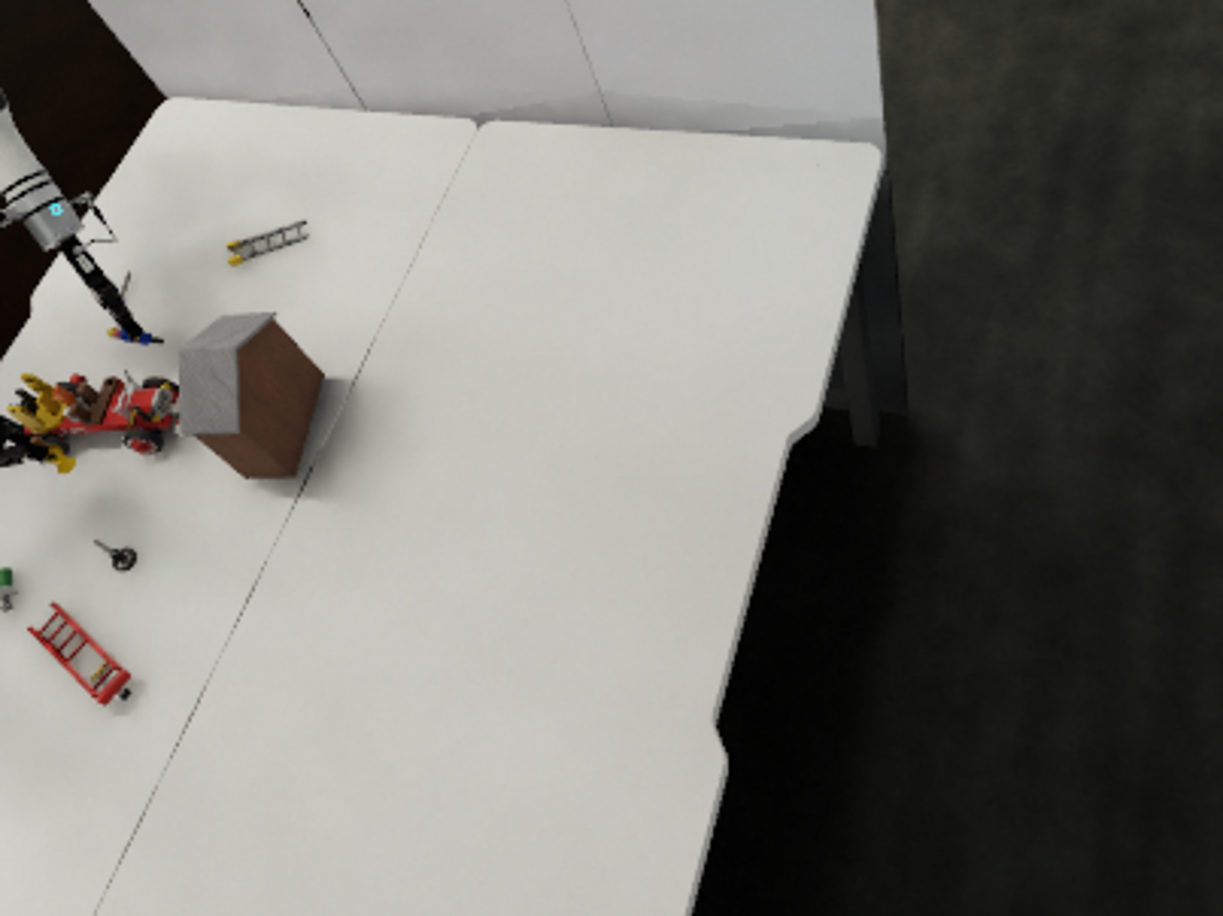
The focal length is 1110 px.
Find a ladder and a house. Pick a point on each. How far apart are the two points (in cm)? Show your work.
Ladder: at (86, 683), depth ≈ 125.3 cm
House: at (265, 368), depth ≈ 132.2 cm
Offset in the image plane ≈ 39.7 cm
Depth offset = 132.2 - 125.3 = 6.9 cm
Straight-line distance = sqrt(offset in the image plane^2 + depth offset^2) = sqrt(39.7^2 + 6.9^2) = 40.3 cm
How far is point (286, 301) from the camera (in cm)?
153.8
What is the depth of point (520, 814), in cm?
109.6
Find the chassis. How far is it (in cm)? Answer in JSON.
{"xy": [153, 407], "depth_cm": 139.9}
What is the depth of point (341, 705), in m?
1.202
